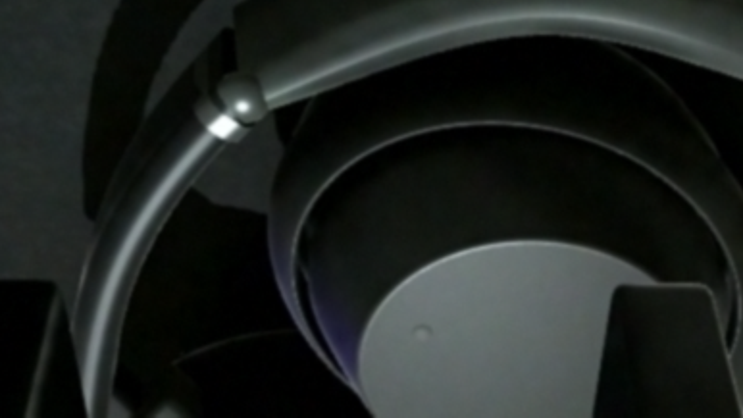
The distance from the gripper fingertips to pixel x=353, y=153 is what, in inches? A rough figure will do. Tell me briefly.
4 inches, roughly.
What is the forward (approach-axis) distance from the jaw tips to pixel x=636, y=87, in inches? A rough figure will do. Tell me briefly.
4 inches.
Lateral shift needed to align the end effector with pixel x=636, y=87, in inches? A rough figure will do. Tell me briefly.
Approximately 2 inches right.
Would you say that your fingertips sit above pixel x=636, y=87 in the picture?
No.
